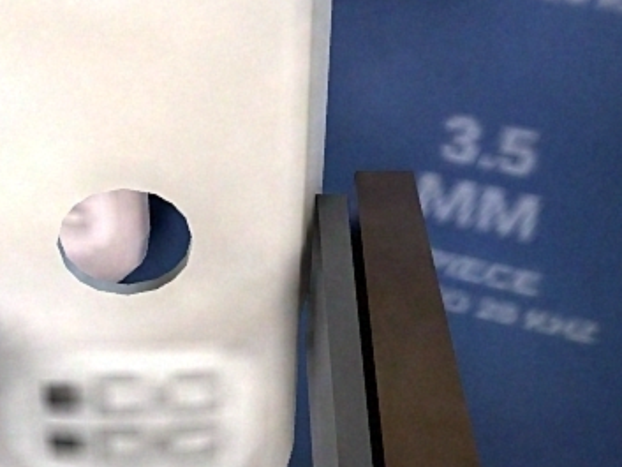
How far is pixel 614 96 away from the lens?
154mm

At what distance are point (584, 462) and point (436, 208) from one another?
3.5 centimetres

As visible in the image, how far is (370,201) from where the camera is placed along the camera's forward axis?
10.9cm

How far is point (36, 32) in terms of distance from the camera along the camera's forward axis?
3.70 inches

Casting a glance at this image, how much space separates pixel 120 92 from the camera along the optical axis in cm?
9.7

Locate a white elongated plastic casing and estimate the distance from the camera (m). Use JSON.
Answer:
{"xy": [201, 39], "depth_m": 0.095}

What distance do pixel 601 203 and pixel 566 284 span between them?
1.1 cm

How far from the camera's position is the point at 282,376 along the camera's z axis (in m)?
0.113

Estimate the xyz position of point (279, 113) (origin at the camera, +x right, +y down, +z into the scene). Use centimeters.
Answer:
(-0.2, -0.7, 9.9)

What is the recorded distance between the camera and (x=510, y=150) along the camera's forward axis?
16.0cm

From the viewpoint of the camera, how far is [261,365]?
4.41 inches

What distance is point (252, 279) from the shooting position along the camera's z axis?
0.350 ft

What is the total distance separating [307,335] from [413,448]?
24mm

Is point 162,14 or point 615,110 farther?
point 615,110

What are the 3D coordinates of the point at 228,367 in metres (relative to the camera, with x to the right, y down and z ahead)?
(-0.006, 0.009, 0.112)

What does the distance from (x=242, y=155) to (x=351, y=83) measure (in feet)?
0.200
